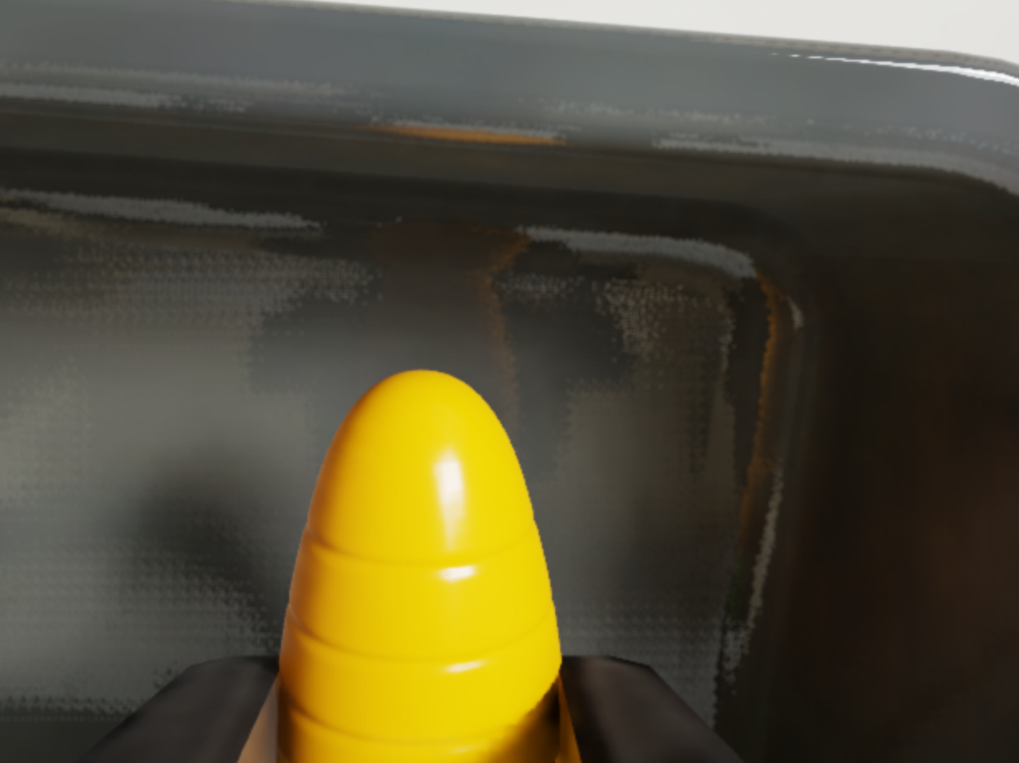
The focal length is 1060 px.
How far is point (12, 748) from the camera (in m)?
0.194
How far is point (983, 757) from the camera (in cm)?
13.1
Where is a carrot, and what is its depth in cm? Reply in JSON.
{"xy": [447, 645], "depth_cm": 11.4}
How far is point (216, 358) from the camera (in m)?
0.177
